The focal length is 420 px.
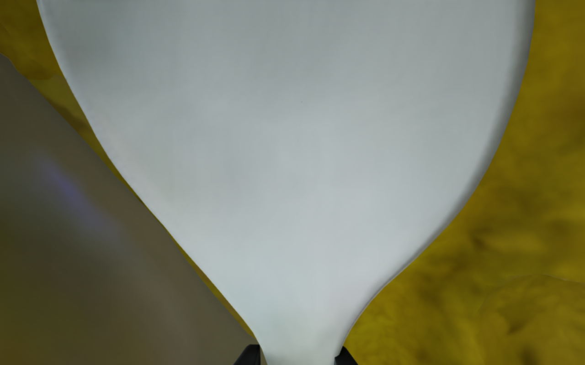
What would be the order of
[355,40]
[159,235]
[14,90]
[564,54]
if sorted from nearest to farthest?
1. [355,40]
2. [564,54]
3. [14,90]
4. [159,235]

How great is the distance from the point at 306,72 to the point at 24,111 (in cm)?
9.3

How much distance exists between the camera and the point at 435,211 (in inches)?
2.72

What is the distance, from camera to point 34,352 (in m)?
0.093

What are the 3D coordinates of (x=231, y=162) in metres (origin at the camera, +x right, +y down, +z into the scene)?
(-0.011, -0.004, 0.074)

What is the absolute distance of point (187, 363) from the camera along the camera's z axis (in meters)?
0.131

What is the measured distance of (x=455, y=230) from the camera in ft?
0.391

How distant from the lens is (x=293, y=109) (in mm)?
67

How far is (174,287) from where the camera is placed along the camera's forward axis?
0.140m

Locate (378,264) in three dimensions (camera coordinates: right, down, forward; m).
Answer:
(0.016, 0.016, 0.079)

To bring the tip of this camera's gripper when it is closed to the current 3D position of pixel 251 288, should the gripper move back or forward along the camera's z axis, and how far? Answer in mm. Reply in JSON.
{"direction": "back", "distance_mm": 17}

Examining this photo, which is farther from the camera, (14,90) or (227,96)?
(14,90)

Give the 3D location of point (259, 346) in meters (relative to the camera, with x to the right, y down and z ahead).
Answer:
(-0.008, 0.040, 0.100)

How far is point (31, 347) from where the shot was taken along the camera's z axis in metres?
0.093

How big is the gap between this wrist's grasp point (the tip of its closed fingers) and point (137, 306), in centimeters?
5.1

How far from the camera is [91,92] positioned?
6.5 centimetres

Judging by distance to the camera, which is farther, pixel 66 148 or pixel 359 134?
pixel 66 148

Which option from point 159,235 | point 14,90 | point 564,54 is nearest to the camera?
point 564,54

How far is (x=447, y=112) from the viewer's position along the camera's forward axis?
0.060 m

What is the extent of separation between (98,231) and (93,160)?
0.024 metres

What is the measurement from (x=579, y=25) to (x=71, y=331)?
0.132 m

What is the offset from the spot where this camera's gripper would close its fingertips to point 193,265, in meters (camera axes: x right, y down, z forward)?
(-0.037, -0.016, 0.046)

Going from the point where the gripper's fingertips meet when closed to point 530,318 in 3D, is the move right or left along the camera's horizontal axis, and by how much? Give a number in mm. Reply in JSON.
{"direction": "right", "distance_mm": 75}

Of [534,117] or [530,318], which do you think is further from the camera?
[530,318]

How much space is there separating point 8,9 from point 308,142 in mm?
89
